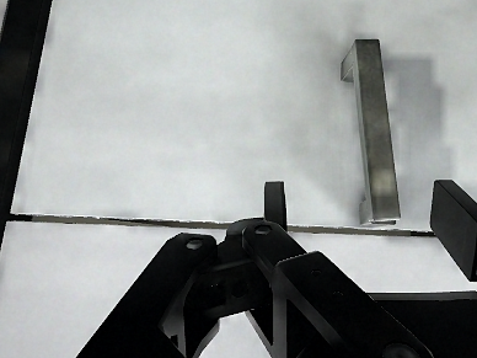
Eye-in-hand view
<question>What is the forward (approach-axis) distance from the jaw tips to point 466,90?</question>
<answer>I'd say 7.1 centimeters.</answer>
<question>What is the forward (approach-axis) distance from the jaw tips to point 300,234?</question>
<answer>I'd say 2.9 centimeters.</answer>
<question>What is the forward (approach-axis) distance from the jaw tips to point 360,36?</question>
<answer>I'd say 8.5 centimeters.</answer>
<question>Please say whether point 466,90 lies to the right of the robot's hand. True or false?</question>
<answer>true</answer>
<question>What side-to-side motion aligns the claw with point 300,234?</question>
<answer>Estimate: 2.0 centimeters left.</answer>
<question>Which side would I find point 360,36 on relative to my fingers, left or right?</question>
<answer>Right for point 360,36.</answer>
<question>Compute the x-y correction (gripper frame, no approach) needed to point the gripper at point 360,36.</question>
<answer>Shift 1.7 centimeters right and 6.1 centimeters up.</answer>
